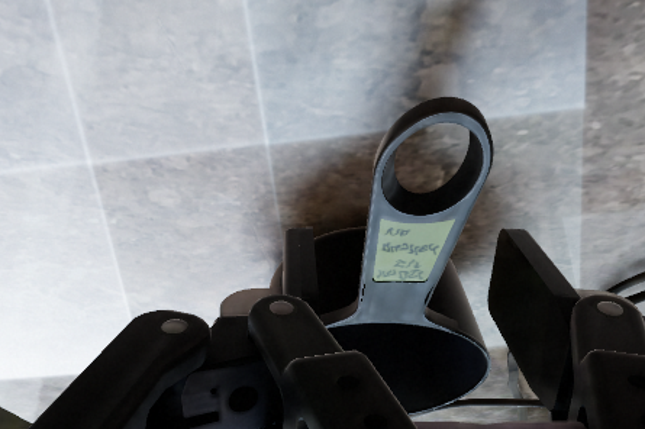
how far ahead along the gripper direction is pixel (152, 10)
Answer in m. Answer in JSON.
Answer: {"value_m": 0.01}
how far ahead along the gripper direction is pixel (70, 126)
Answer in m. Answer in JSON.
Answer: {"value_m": 0.03}
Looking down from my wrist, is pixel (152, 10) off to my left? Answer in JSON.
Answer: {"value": true}
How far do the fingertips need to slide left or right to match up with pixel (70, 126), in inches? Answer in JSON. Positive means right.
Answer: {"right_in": -3}
